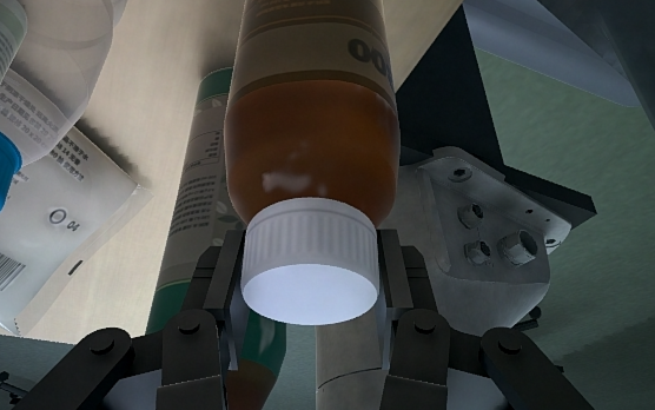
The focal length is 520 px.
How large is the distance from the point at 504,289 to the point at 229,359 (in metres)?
0.267

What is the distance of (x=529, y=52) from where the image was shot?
2.342 ft

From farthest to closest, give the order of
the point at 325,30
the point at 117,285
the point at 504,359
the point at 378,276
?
the point at 117,285 → the point at 325,30 → the point at 378,276 → the point at 504,359

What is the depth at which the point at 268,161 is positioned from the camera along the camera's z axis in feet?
0.480

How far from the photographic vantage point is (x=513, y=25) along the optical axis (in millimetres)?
685

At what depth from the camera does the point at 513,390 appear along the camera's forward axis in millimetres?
107

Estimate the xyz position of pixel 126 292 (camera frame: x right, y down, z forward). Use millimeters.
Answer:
(-213, 93, 558)

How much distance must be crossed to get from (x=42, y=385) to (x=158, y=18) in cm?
22.7

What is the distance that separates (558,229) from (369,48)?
0.318m

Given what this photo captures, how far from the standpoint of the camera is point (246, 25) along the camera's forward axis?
185mm

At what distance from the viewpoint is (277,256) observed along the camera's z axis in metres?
0.132

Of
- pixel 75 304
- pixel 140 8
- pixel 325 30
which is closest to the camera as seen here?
pixel 325 30

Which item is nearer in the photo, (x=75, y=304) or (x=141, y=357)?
(x=141, y=357)

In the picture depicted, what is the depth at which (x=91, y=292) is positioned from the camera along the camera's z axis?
0.557 m

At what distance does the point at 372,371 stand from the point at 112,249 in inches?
11.55

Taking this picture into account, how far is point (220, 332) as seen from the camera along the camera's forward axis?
0.127 m

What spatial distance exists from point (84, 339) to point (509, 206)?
0.342m

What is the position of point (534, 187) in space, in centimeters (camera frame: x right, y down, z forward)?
(15.5, -1.3, 39.2)

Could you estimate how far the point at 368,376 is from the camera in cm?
30.3

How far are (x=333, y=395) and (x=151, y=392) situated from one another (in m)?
0.209

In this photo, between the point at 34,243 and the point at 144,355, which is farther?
the point at 34,243

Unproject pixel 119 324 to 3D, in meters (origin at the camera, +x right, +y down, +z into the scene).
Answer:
(-0.248, 0.142, 0.627)

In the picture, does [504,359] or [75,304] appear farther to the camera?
[75,304]
